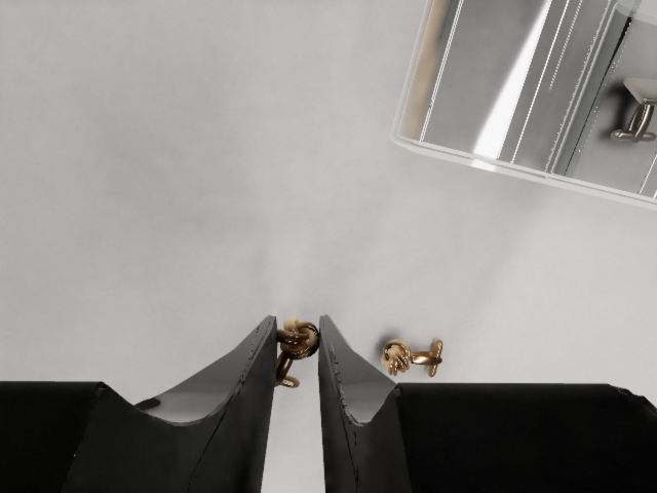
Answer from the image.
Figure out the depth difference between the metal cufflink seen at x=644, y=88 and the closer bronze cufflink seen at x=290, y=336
About 21 mm
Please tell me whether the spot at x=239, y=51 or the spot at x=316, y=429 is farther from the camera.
The spot at x=316, y=429
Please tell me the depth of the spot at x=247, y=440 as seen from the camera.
About 97 mm
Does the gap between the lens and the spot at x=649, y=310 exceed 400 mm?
No
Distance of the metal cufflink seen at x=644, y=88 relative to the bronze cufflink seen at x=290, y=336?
About 150 mm
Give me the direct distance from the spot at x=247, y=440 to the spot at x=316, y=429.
About 118 mm
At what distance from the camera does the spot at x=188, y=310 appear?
About 184 mm
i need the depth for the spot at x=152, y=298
About 182 mm
